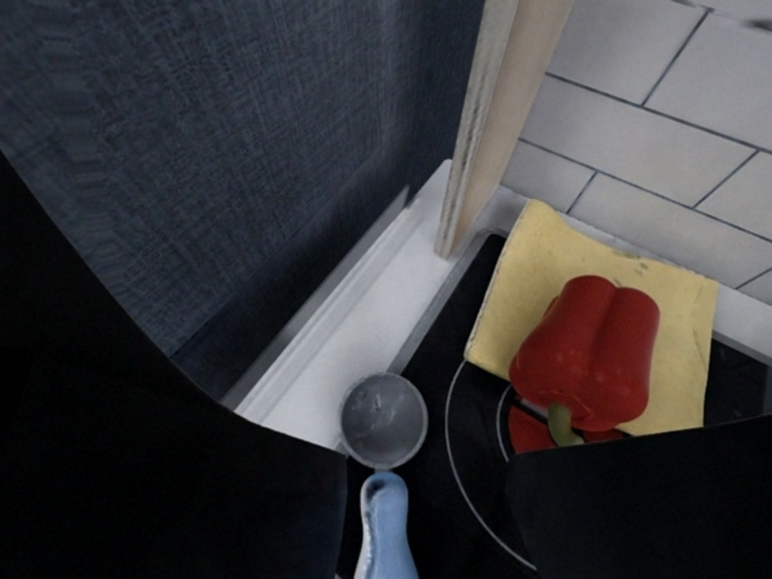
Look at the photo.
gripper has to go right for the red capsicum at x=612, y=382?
yes
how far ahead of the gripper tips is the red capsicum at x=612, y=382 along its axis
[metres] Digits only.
0.034
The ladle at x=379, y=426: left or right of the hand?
left
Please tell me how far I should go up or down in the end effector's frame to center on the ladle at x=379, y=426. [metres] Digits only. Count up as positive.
-0.033
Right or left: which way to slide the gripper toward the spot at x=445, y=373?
right
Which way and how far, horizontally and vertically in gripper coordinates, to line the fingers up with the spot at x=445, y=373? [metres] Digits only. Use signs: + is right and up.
[+0.019, -0.016]
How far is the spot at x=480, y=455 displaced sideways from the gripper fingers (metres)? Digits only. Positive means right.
+0.031
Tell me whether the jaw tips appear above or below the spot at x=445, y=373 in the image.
below
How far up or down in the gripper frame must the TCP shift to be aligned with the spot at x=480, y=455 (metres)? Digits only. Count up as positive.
-0.043
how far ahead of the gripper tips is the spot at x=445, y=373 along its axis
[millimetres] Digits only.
82
